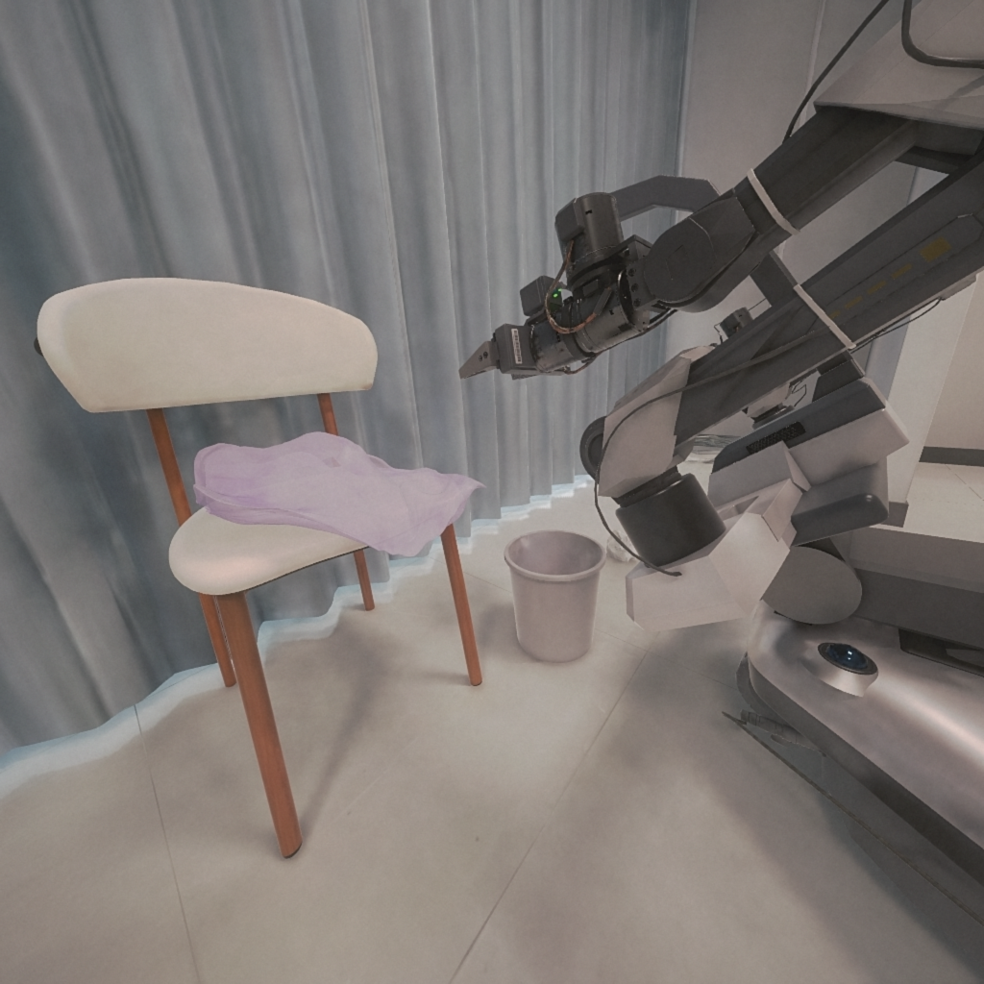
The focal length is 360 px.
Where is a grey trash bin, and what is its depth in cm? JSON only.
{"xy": [554, 616], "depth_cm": 76.2}
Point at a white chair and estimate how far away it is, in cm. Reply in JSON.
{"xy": [123, 350], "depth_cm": 54.8}
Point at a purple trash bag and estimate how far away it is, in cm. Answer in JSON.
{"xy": [388, 503], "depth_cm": 53.1}
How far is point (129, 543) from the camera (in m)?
0.708
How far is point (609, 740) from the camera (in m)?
0.639
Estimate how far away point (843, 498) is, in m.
0.375
